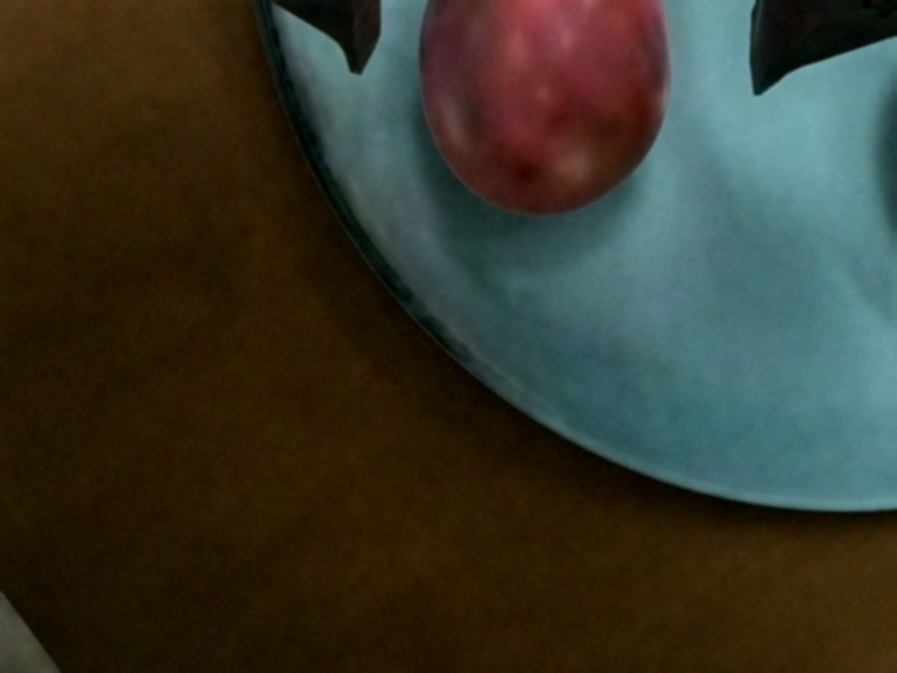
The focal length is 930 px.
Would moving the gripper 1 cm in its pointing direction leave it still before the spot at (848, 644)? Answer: yes
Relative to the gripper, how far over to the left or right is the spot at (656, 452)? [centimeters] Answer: It comes to 2.5 cm to the right.
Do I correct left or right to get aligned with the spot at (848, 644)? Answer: Hmm, right.
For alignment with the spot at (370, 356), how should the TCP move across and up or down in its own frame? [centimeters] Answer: You'd move 3.5 cm to the left and 6.2 cm down.
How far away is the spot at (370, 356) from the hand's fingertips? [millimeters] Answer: roughly 78 mm
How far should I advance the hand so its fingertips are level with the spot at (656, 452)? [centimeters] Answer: Around 1.2 cm to go.
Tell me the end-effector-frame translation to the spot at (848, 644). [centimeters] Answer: The hand-frame displacement from the fingertips to the spot at (848, 644) is 7.8 cm to the right, 13.1 cm down and 3.2 cm forward.
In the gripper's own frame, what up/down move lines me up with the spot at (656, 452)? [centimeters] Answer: You'd move 8.2 cm down.
